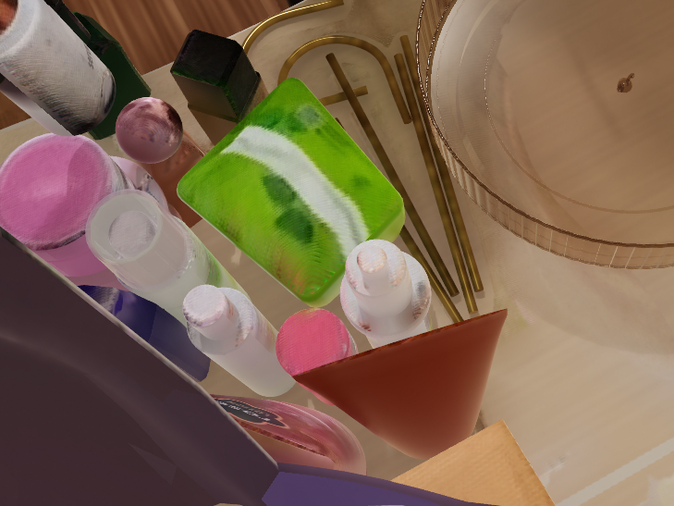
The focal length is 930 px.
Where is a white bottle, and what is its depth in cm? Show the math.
Location: (53, 50)
Edges: (4, 94), (70, 28)
Apparent size = sqrt((70 - 4)^2 + (94 - 28)^2) = 93 px
Real size ≈ 3.9 cm
Depth = focal length * real size / apparent size = 930 * 3.9 / 93 = 39.0 cm
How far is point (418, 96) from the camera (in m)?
0.570
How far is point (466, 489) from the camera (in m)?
0.318
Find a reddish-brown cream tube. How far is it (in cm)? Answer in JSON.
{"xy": [421, 420], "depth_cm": 40.7}
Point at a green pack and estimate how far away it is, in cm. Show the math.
Location: (307, 215)
Edges: (243, 252), (355, 143)
Apparent size = sqrt((355 - 243)^2 + (252 - 143)^2) = 156 px
Real size ≈ 8.0 cm
Depth = focal length * real size / apparent size = 930 * 8.0 / 156 = 47.7 cm
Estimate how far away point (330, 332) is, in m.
0.448
